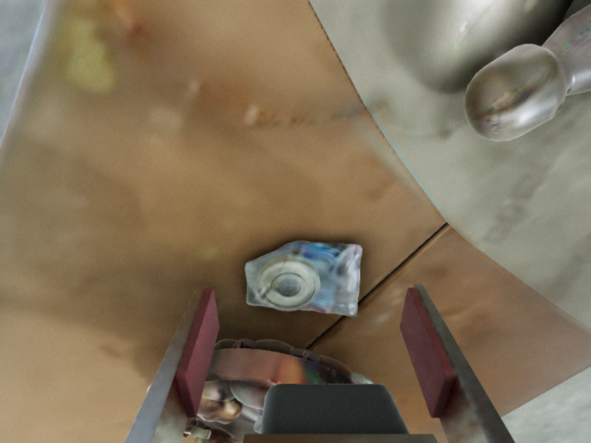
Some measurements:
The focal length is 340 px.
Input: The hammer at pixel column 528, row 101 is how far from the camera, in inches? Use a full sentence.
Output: The hammer at pixel column 528, row 101 lies at roughly 4.2 inches from the camera.
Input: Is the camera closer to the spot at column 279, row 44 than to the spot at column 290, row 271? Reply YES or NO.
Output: YES
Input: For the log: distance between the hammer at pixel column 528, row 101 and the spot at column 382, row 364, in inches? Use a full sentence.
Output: As the crow flies, the hammer at pixel column 528, row 101 to the spot at column 382, row 364 is 6.9 inches.
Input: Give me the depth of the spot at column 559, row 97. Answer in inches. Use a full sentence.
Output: From the lens, the spot at column 559, row 97 is about 4.2 inches away.
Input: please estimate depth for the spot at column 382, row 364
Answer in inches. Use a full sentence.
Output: The camera depth at the spot at column 382, row 364 is 8.8 inches.
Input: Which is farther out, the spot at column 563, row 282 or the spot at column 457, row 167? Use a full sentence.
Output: Out of the spot at column 563, row 282 and the spot at column 457, row 167, the one further from the camera is the spot at column 563, row 282.
